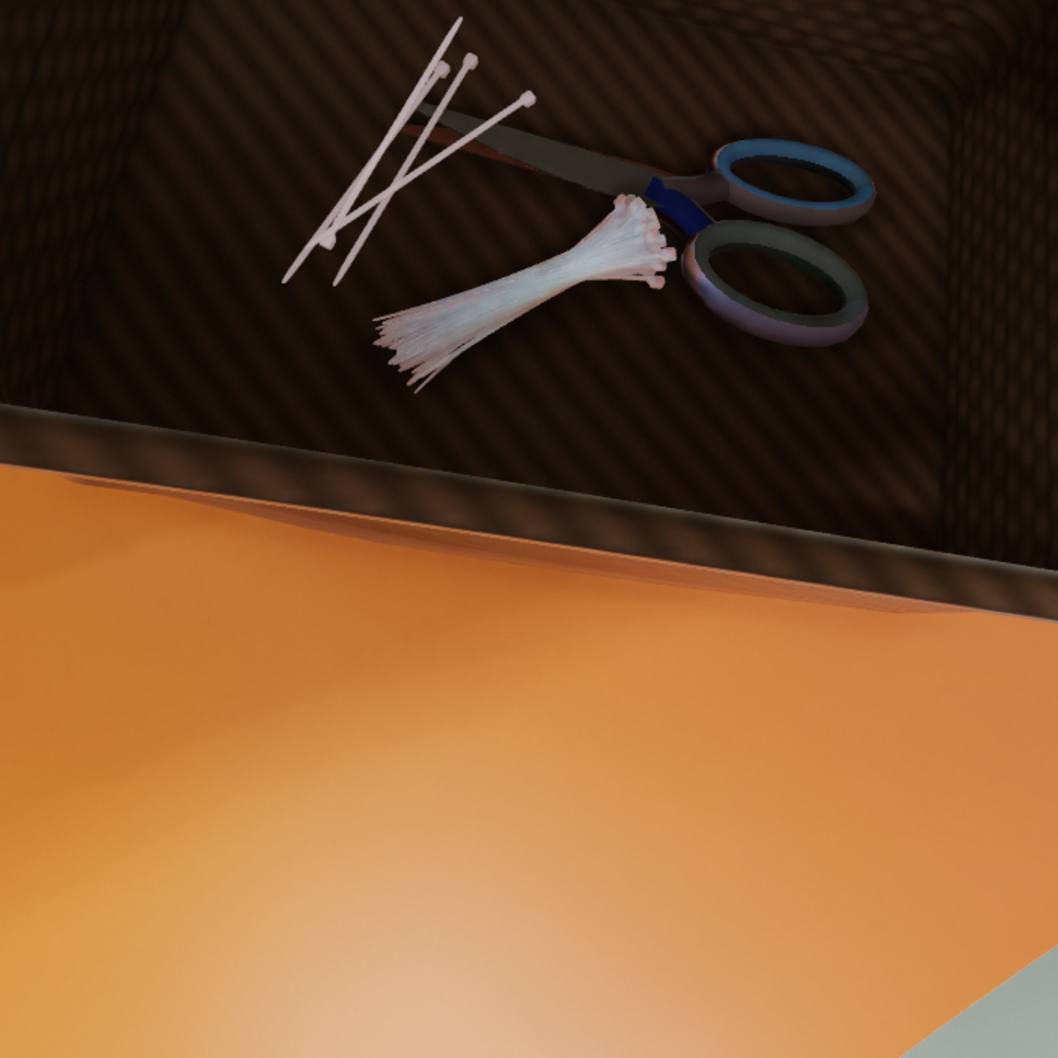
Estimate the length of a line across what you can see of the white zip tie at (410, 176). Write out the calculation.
True size ≈ 9.8 cm
Edges: (304, 248), (534, 94)
Apparent size = sqrt((534 - 304)^2 + (248 - 94)^2) = 277 px
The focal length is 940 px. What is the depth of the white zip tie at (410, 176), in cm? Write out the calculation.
Depth = focal length * true size / apparent size = 940 * 9.8 / 277 = 33.3 cm
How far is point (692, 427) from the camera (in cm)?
33.4
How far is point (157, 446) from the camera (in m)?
0.169
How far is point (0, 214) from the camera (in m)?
0.249
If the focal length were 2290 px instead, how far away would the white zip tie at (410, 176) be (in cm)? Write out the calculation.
Depth = focal length * true size / apparent size = 2290 * 9.8 / 277 = 81.0 cm
